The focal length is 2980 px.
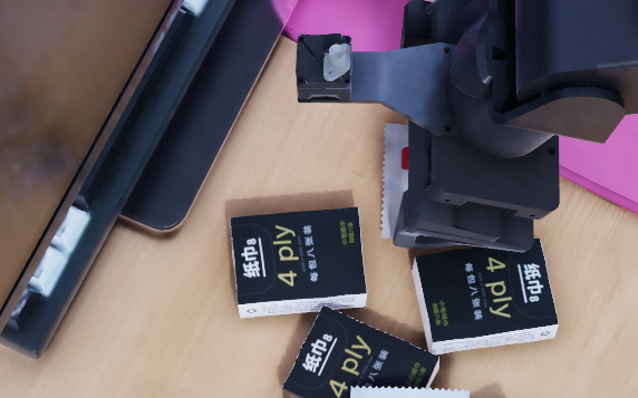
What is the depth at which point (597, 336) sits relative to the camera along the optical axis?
1.47m

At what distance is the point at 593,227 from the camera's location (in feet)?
4.90

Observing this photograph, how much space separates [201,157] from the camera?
1.50 meters

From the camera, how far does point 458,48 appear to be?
1383 millimetres

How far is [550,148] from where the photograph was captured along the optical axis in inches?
55.89

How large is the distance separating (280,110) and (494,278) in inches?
5.77

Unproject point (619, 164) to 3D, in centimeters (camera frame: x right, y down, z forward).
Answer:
(15.2, -1.7, 150.3)

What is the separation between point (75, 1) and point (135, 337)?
0.873ft

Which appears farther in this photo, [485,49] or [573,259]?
[573,259]

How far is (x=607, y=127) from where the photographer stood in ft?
4.42

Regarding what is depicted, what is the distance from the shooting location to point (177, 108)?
1.51 metres

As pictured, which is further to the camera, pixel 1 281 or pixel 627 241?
pixel 627 241

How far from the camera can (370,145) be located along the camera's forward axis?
1511 millimetres

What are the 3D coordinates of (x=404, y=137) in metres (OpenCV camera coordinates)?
(0.043, -0.031, 1.503)

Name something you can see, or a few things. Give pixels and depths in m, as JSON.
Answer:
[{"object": "black tissue pack", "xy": [472, 310], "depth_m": 1.453}]

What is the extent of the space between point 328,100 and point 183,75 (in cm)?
13.7

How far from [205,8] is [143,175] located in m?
0.09
